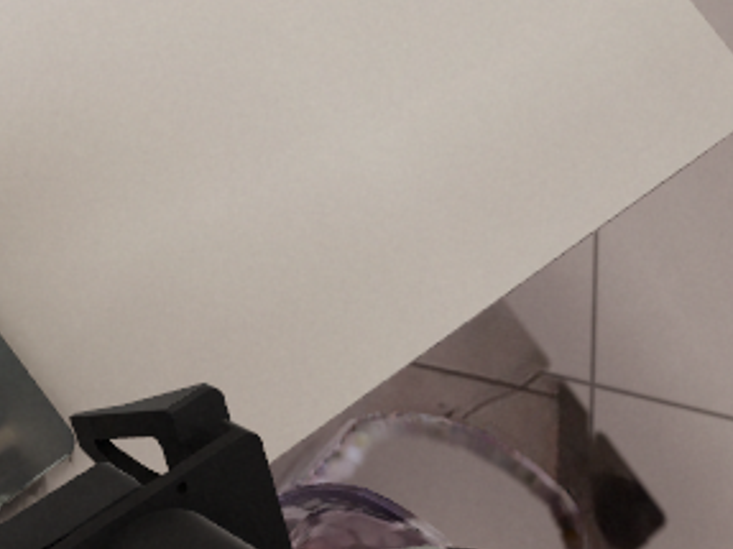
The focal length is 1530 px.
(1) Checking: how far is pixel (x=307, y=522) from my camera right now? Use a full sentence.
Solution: In camera coordinates, pixel (x=307, y=522) has a depth of 1.29 metres.
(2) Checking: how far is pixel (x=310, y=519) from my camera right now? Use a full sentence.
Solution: In camera coordinates, pixel (x=310, y=519) has a depth of 1.29 metres.
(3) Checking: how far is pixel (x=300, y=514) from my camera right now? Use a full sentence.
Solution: In camera coordinates, pixel (x=300, y=514) has a depth of 1.36 metres.
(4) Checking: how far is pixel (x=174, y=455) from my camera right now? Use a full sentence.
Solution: In camera coordinates, pixel (x=174, y=455) has a depth of 0.50 metres.
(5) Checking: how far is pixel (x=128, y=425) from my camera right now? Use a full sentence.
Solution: In camera coordinates, pixel (x=128, y=425) has a depth of 0.51 metres.
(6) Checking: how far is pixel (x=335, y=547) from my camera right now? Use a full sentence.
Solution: In camera coordinates, pixel (x=335, y=547) has a depth of 1.37 metres.
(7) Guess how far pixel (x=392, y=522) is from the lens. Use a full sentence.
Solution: The estimated depth of pixel (x=392, y=522) from the camera is 1.31 metres.
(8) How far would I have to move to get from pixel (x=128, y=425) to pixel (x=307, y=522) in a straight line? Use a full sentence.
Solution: Taking depth into account, pixel (x=128, y=425) and pixel (x=307, y=522) are 0.79 metres apart.
